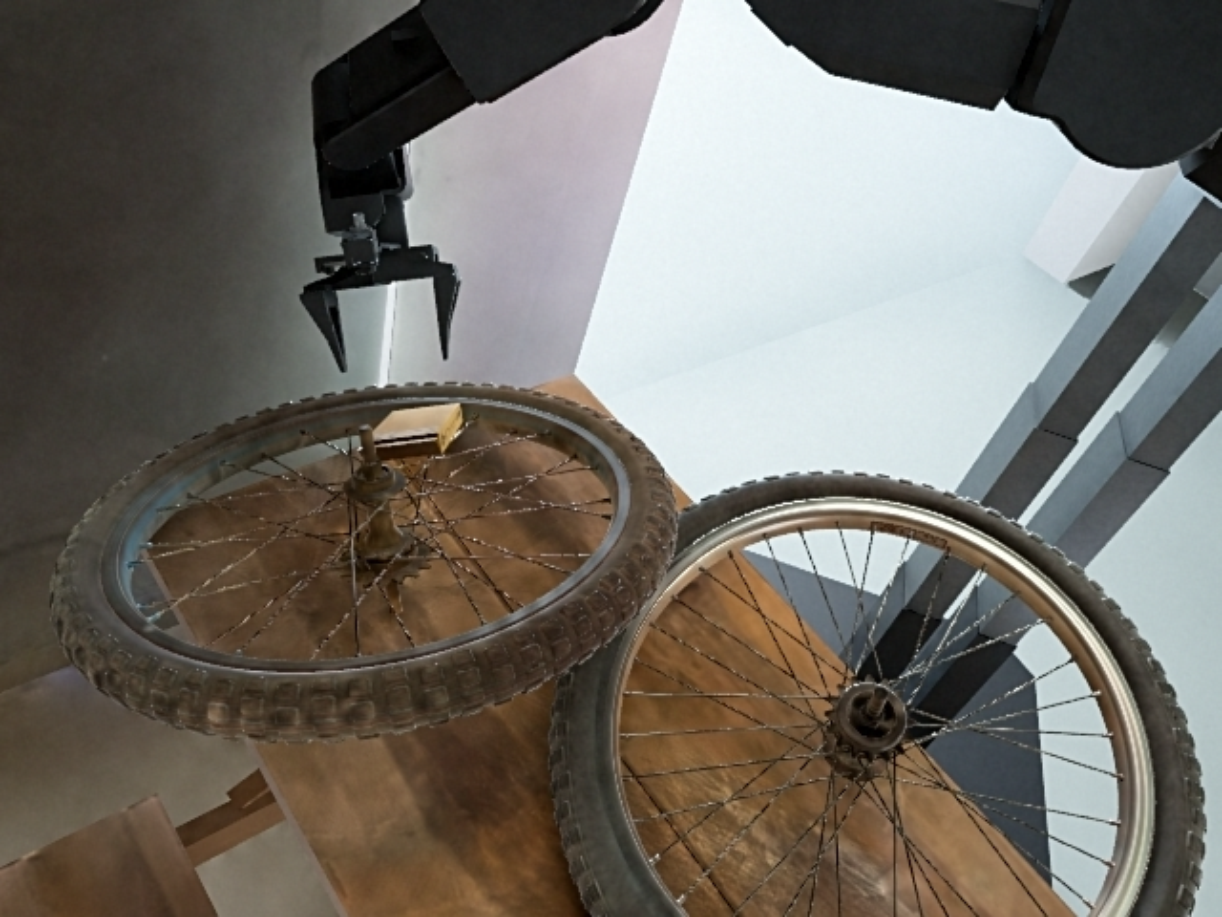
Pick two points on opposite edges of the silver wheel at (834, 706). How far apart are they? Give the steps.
Actual span ≈ 41.9 cm
Edges: (605, 706), (1137, 706)
Apparent span = 1137 - 605 = 532 px
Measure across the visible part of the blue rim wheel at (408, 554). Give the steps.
Actual span ≈ 46.0 cm
Edges: (51, 626), (675, 501)
Apparent span = sqrt((675 - 51)^2 + (626 - 501)^2) = 636 px
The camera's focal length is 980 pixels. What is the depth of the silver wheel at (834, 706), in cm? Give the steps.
Depth = focal length * actual span / apparent span = 980 * 41.9 / 532 = 77.2 cm
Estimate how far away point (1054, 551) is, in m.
0.85
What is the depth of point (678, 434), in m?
2.21
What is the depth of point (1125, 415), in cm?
100.2
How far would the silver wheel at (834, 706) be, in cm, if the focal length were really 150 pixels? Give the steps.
Depth = focal length * actual span / apparent span = 150 * 41.9 / 532 = 11.8 cm
